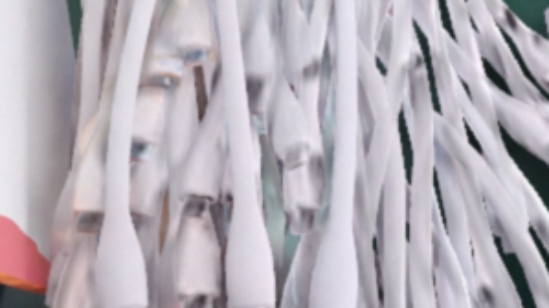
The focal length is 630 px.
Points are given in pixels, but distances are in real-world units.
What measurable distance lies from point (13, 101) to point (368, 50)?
0.120m

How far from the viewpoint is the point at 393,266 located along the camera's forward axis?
0.590 ft

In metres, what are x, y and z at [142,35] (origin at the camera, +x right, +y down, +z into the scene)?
(-0.043, -0.038, 0.215)

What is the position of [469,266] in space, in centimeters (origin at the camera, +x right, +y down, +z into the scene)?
(6.1, 3.5, 19.2)

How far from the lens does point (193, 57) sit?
21.1 cm

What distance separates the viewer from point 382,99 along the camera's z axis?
0.682ft

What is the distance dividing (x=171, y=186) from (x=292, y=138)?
0.129 feet

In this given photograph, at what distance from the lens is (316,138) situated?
0.193 meters

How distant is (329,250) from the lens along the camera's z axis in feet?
0.567

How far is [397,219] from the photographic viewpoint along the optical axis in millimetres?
186

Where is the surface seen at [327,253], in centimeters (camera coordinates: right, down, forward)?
(1.5, 2.8, 17.2)

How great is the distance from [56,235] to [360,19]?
127mm

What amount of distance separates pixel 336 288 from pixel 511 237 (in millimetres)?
69

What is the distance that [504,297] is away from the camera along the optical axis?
0.603 feet

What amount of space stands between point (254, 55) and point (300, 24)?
0.063ft

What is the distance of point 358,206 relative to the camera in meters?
0.188

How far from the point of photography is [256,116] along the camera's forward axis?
0.206m
